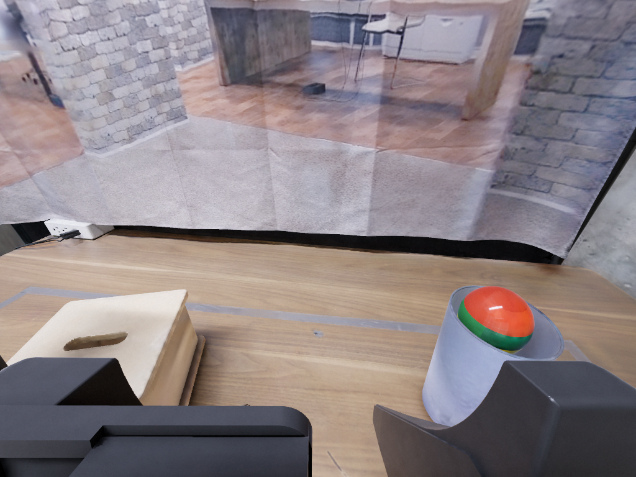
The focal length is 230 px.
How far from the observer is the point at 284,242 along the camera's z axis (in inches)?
26.36

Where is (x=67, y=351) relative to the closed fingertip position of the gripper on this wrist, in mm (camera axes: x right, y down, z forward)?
(-264, 21, 114)

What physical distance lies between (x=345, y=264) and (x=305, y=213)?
0.527ft

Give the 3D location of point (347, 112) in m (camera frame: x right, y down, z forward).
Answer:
(0.057, -0.245, 0.453)

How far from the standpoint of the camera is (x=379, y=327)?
1.367 feet

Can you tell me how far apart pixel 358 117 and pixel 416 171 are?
16.1 cm

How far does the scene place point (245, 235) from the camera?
702mm

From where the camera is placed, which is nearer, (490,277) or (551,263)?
(490,277)

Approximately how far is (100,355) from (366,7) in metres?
0.599

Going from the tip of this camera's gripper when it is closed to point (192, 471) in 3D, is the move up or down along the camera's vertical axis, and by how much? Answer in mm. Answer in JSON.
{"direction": "up", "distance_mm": 71}

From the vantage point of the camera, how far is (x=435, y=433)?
74 mm

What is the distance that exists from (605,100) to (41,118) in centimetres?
113.0

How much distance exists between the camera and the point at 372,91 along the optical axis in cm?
42.7

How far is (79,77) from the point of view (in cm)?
48.3

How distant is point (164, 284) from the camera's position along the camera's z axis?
509 mm

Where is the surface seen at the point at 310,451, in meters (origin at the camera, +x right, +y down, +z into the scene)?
(-0.001, 0.031, 0.034)

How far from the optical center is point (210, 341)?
38.8 cm

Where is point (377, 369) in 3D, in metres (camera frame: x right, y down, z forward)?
(0.090, 0.197, 0.350)

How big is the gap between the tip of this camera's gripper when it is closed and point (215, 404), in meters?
0.248

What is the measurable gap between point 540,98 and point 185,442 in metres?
0.622

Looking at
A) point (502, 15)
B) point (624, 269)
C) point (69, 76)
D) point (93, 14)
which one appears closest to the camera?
point (502, 15)

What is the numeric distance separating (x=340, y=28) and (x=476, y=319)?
0.475 metres

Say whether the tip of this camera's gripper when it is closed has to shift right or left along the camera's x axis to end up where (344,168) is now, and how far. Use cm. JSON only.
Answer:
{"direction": "right", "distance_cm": 6.0}

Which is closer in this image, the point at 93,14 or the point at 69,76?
the point at 93,14

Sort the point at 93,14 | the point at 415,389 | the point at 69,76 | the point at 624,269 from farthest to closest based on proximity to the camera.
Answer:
the point at 624,269 > the point at 69,76 > the point at 93,14 > the point at 415,389

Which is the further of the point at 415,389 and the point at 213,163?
the point at 213,163

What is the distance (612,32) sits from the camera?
14.31 inches
